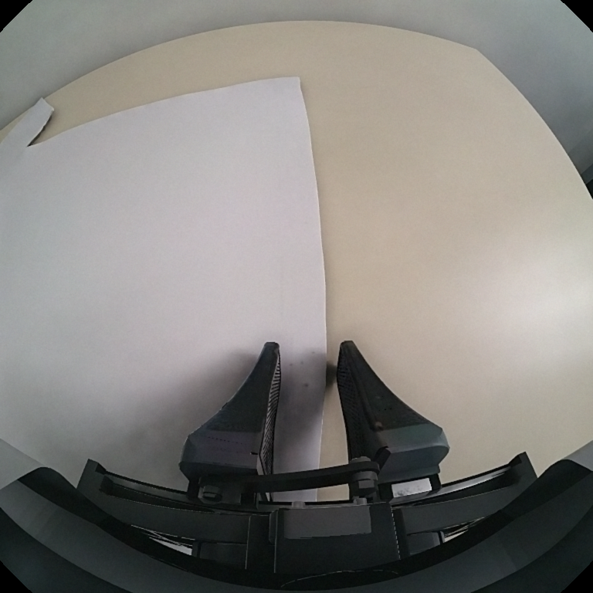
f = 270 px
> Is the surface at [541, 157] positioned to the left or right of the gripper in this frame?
right
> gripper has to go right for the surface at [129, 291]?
No.
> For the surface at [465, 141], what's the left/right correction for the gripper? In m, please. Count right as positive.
0.153
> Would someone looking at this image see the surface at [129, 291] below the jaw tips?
No.
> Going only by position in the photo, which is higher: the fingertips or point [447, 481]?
The fingertips.
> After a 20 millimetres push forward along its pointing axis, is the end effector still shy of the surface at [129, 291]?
Yes.
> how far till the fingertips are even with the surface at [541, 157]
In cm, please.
15.8
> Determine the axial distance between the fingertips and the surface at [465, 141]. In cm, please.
14.2
